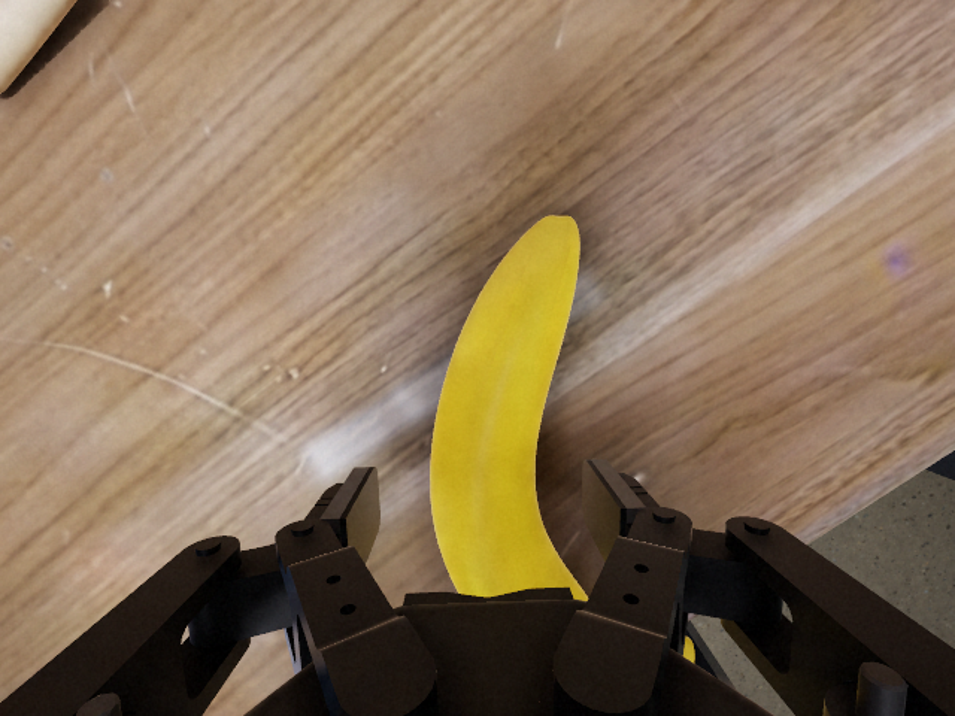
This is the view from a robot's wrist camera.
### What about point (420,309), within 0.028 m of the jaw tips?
No

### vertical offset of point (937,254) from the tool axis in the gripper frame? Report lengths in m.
Seen from the wrist camera, point (937,254) sits off the gripper axis vertically, at 0.079 m up.

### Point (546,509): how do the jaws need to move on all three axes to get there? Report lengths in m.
The TCP reaches point (546,509) after a tool-frame translation of 0.027 m right, 0.020 m down and 0.027 m forward.

